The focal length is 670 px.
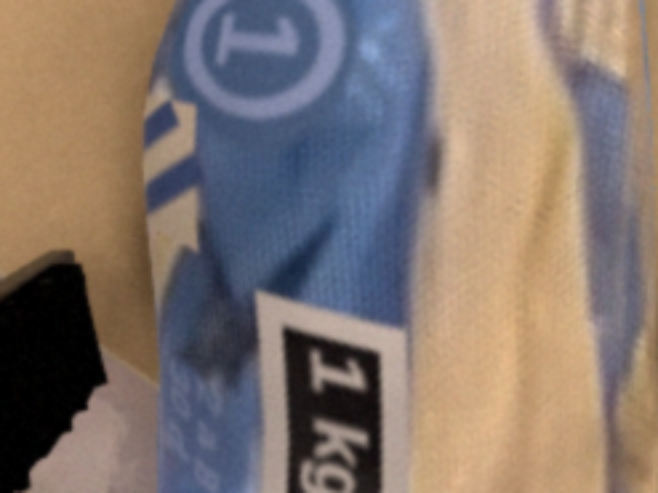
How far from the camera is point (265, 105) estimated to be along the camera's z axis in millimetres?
83

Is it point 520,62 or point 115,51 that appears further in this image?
point 115,51

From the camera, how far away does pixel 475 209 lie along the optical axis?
0.263 feet

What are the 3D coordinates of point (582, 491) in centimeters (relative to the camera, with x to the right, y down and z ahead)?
(3.4, 3.4, 8.3)

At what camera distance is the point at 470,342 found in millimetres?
81

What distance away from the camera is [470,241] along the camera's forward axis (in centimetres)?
8.0

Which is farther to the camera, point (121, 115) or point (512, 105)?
point (121, 115)

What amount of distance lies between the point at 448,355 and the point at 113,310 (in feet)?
0.20

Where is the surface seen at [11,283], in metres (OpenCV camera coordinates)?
(-0.041, 0.004, 0.080)

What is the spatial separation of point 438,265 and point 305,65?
30 mm

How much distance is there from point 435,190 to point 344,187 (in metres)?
0.01

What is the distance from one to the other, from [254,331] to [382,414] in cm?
1.9

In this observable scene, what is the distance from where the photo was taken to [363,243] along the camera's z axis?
8.1cm

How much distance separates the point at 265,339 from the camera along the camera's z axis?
0.274ft

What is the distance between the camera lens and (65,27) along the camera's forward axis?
0.10m

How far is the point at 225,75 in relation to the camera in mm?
87

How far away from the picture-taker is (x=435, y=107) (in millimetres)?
80

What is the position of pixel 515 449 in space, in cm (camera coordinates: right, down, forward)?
(2.4, 2.6, 8.1)
